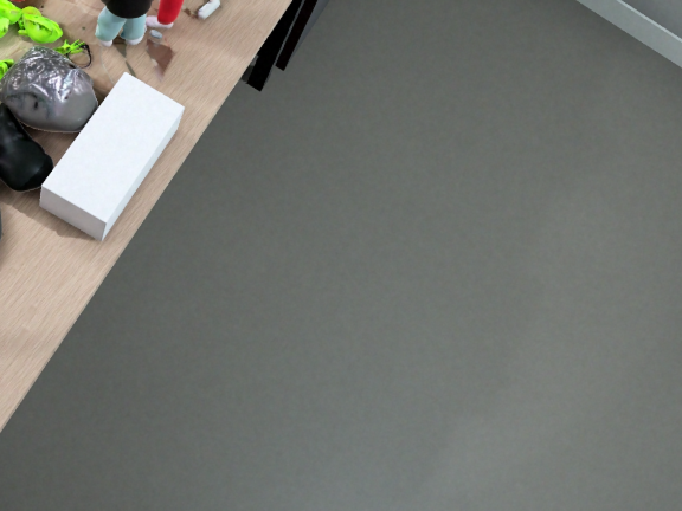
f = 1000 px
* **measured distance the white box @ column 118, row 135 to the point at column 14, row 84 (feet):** 0.5
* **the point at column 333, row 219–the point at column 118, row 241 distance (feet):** 3.3
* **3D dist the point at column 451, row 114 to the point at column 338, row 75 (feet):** 1.0
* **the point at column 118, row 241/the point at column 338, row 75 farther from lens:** point at column 338, row 75
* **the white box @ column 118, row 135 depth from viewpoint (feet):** 4.7
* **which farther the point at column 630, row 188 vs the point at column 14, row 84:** point at column 630, row 188
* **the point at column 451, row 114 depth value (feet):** 8.6
